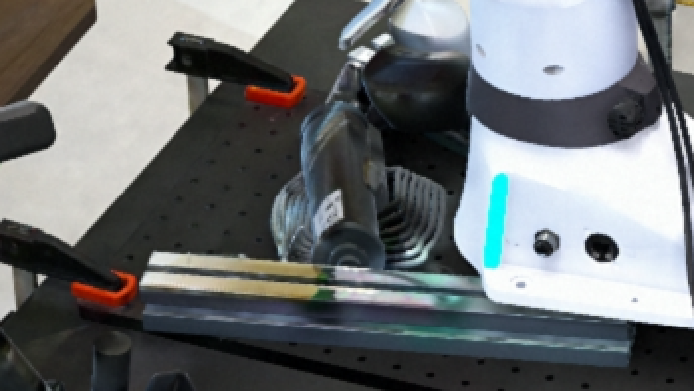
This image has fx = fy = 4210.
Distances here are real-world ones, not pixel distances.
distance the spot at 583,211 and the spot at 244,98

~1.4 ft.

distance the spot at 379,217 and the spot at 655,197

~0.8 ft.

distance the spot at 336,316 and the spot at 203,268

~0.3 ft.

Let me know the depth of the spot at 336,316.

~9.2 ft.

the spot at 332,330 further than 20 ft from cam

No.

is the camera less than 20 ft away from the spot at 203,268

Yes.

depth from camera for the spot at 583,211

~9.0 ft.

